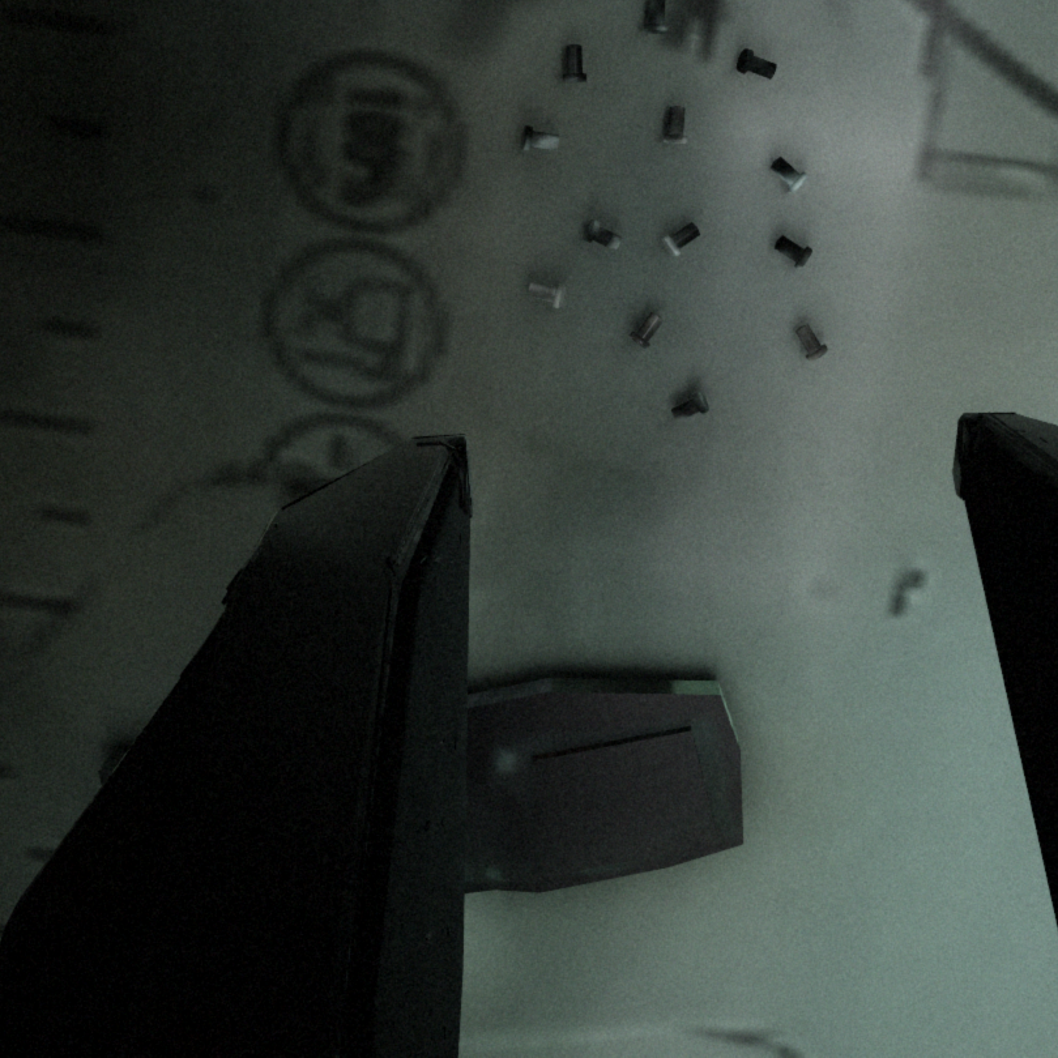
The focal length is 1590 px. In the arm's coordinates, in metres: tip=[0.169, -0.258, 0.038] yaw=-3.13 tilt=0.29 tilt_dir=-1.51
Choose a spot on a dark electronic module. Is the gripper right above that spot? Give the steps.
Dark electronic module: at (623, 759)
Spot straight below the gripper: (664, 272)
Offset right in the picture: about -0.007 m
Offset up in the picture: about -0.050 m
Picture right, in the arm's axes = (cos(yaw), sin(yaw)) = (cos(-3.13), sin(-3.13)) = (-1.000, -0.012)
Picture up, in the arm's axes = (-sin(yaw), cos(yaw)) = (0.012, -1.000)
Move = offset right * picture right + offset up * picture up = -0.007 * (-1.000, -0.012) + (-0.050) * (0.012, -1.000) = (0.006, 0.050) m
Goal = tip + move = (0.169, -0.258) + (0.006, 0.050) = (0.175, -0.208) m
Length of the move = sqrt(0.006^2 + 0.050^2) = 0.050 m
Lined up (within 0.02 m)? 0.050 >= 0.02, so no
